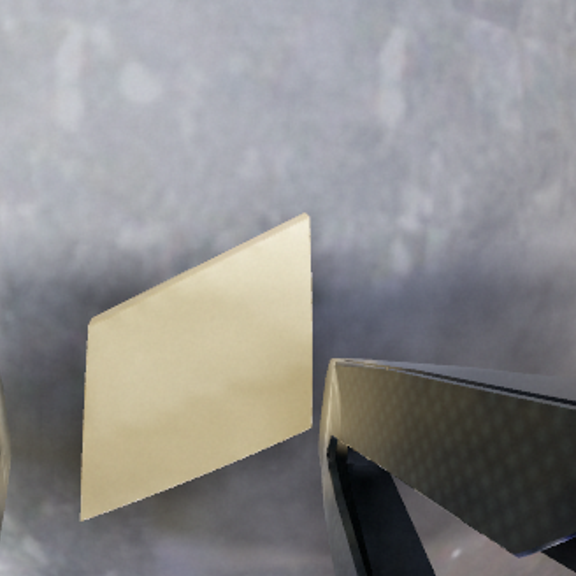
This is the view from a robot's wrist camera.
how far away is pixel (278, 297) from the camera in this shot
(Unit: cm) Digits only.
7.4
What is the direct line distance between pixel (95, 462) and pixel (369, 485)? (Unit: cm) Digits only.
4.0
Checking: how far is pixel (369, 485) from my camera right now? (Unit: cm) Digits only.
6.4
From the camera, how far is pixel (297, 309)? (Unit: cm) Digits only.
7.5
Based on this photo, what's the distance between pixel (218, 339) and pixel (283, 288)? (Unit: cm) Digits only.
1.1
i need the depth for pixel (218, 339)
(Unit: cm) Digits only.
7.4
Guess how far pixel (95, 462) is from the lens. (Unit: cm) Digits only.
7.7
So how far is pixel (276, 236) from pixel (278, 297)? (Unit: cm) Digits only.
0.8
